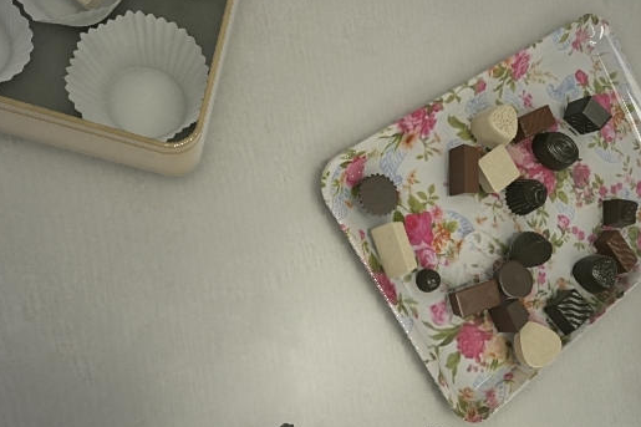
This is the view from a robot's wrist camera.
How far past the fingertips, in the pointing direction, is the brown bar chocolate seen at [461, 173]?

22.4 centimetres in the pointing direction.

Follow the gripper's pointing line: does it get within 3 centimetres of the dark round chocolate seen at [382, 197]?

no

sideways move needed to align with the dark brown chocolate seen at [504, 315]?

Probably 10.3 centimetres right.

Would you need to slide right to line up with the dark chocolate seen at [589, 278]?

yes

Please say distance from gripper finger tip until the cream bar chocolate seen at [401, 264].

Something like 18.6 centimetres.

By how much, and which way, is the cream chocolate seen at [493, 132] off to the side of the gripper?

9.9 centimetres right to line up with the cream chocolate seen at [493, 132].

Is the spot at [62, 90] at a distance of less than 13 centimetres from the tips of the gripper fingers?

no

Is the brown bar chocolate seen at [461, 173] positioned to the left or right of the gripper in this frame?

Easy: right.

